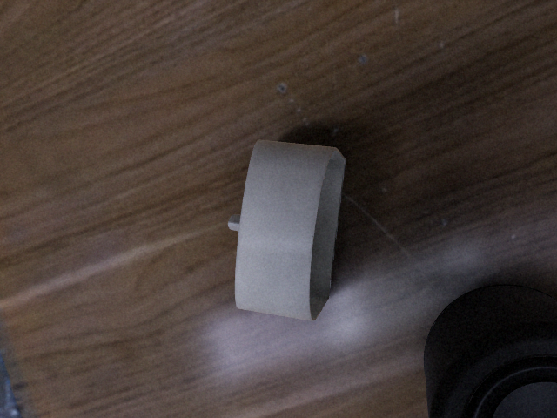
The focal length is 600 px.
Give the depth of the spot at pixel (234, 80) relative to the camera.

13.0 inches.

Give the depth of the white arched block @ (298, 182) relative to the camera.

9.6 inches.

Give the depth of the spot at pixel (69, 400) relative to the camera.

14.1 inches.

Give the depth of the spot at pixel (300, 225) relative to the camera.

9.3 inches.

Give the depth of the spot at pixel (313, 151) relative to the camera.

10.1 inches.

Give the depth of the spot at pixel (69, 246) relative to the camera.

14.0 inches.

